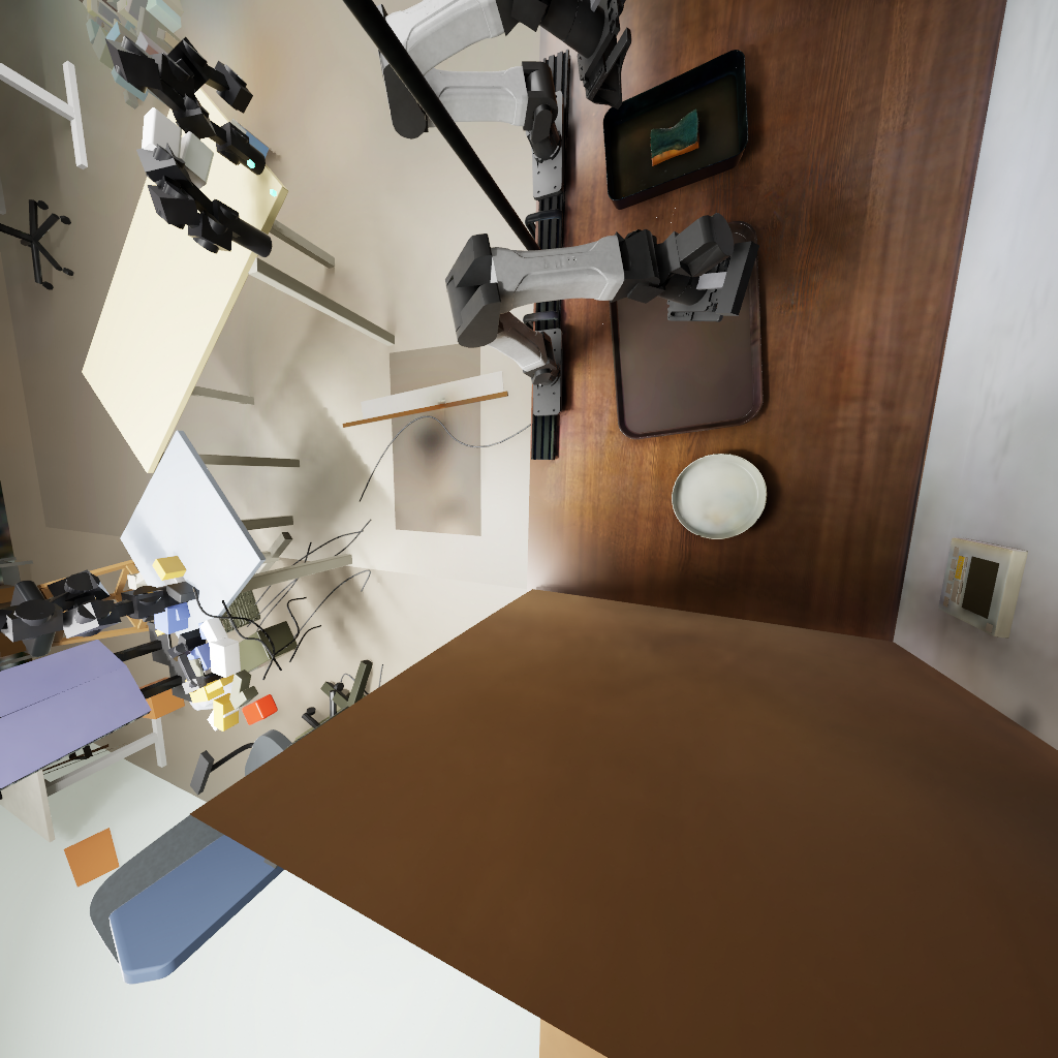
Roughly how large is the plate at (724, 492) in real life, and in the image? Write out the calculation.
True span ≈ 18.6 cm
Opposite edges: (705, 456), (732, 537)
Span in pixels = √((732 − 705)² + (537 − 456)²) = 85 px
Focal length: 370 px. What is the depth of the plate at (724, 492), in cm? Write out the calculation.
Depth = focal length × true span ÷ span in pixels = 370 × 18.6 ÷ 85 = 81.0 cm
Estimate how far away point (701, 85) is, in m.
0.758
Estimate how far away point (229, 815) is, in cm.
31.0
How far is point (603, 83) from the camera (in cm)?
69.6
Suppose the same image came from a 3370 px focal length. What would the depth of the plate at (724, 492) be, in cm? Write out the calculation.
Depth = focal length × true span ÷ span in pixels = 3370 × 18.6 ÷ 85 = 737.4 cm
